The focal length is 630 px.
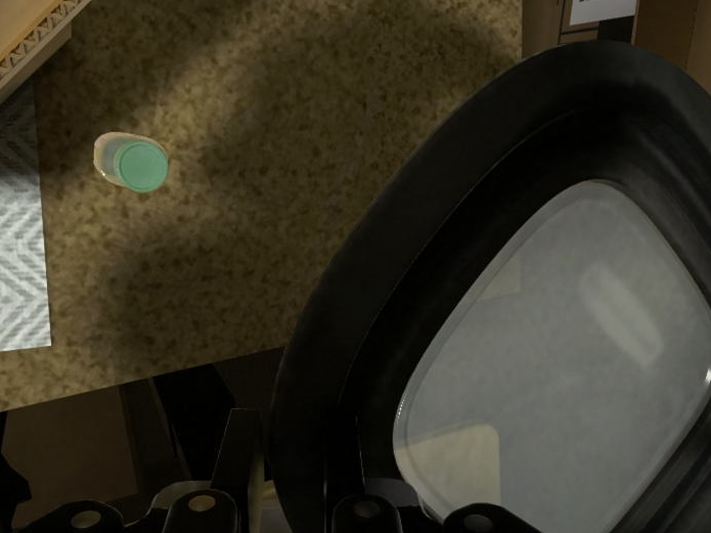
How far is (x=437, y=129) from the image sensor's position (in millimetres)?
153

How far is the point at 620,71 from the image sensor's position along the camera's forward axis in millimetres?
169

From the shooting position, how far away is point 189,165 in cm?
41.3

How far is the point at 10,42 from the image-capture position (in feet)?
0.265

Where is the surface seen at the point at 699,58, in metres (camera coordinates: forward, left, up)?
(0.565, -0.294, 0.178)

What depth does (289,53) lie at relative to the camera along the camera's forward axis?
0.426 m

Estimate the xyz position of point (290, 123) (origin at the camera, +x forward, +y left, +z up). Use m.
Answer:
(0.437, 0.046, 0.100)

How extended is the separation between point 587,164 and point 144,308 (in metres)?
0.326

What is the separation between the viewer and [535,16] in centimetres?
51.0

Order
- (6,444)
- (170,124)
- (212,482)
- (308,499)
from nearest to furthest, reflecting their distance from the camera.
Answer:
(212,482) < (308,499) < (170,124) < (6,444)

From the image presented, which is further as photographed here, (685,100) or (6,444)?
(6,444)

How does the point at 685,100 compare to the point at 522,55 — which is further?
the point at 522,55

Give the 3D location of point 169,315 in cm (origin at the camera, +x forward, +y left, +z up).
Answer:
(42.9, 12.9, -3.4)

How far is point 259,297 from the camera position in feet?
1.493

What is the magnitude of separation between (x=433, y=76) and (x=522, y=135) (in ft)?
1.105

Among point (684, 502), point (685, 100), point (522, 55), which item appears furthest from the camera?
point (522, 55)

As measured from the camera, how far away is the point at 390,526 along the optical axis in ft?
0.345

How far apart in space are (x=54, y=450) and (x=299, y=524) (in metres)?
1.276

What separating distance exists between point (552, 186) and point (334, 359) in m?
0.075

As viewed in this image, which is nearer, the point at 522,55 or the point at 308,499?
the point at 308,499

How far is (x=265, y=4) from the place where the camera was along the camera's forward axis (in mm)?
413

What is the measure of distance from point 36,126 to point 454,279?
0.312 metres

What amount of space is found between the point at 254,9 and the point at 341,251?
316 millimetres
